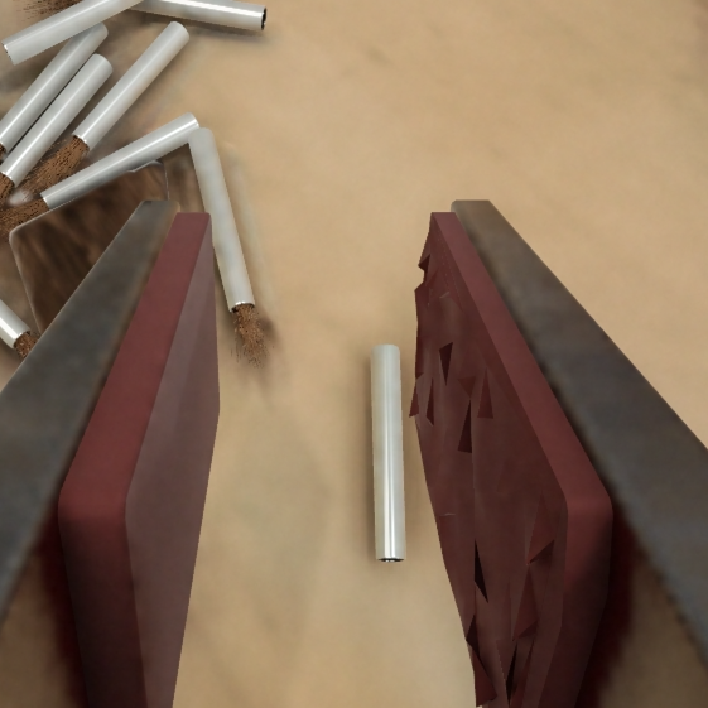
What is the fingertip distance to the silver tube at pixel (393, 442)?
1.6 inches
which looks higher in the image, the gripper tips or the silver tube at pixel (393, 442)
the gripper tips
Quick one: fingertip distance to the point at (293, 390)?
1.7 inches
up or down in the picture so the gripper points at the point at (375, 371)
down
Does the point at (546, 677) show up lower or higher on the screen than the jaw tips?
lower
